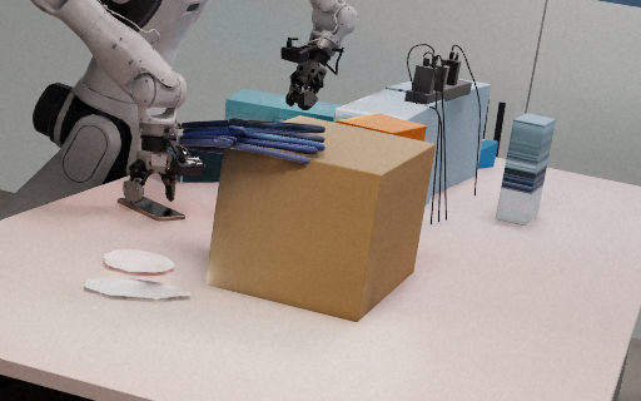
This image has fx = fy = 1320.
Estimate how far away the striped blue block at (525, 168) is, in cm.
339.1
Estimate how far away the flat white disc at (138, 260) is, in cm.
259.9
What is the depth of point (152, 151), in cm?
284.2
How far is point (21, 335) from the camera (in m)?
2.032
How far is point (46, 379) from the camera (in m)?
1.908
